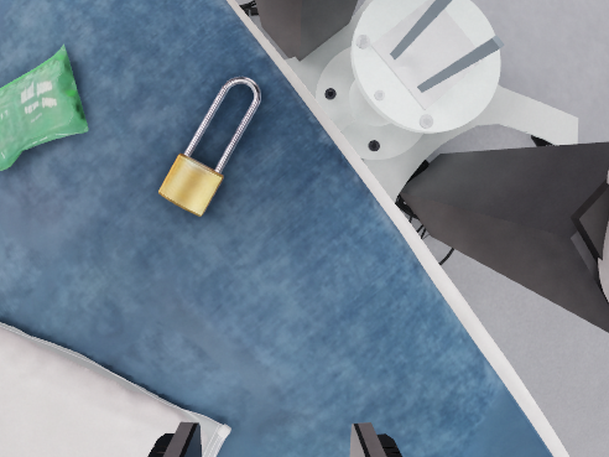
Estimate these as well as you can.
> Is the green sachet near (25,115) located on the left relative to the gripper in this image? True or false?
True
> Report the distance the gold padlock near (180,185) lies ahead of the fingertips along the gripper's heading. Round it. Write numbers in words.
Seventeen centimetres
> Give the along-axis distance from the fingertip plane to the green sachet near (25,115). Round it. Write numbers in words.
Seventeen centimetres
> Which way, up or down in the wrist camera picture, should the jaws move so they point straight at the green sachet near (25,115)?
Up
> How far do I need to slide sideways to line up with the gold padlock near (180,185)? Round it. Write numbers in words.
Seven centimetres to the left
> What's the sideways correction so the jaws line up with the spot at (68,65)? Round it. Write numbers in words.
Seventeen centimetres to the left
